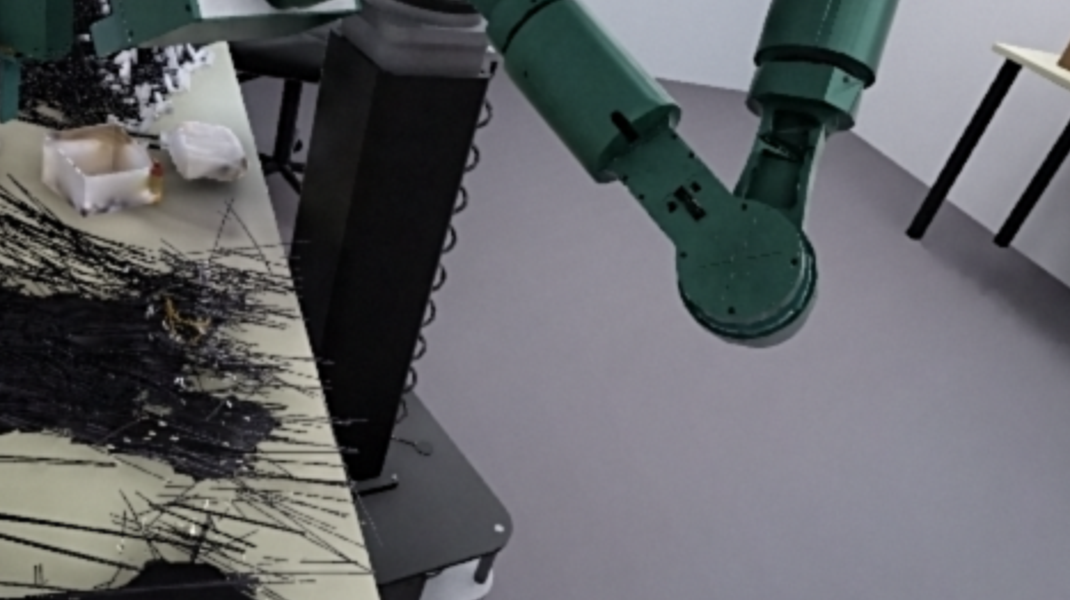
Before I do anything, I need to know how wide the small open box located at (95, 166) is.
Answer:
approx. 12.3 centimeters
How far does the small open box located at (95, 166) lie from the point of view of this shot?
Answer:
approx. 112.4 centimeters
